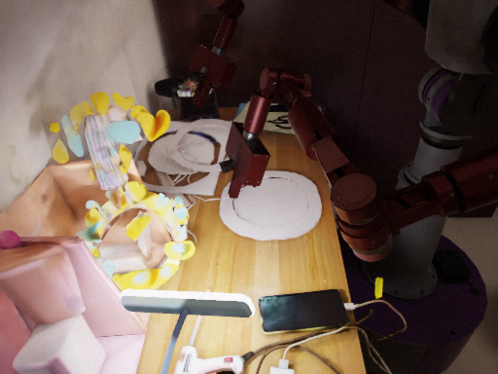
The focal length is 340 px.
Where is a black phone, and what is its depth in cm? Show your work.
Pixel: (284, 313)
Edge pixels: (259, 317), (346, 308)
Span in the image = sqrt((346 - 259)**2 + (317 - 308)**2) = 87 px
True span ~ 16.4 cm
Depth = focal length * true span / span in the image = 340 * 16.4 / 87 = 64.1 cm
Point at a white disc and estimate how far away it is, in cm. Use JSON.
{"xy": [256, 230], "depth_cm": 81.4}
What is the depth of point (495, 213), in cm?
185.6
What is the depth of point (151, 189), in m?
0.959
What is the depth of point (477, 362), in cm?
126.0
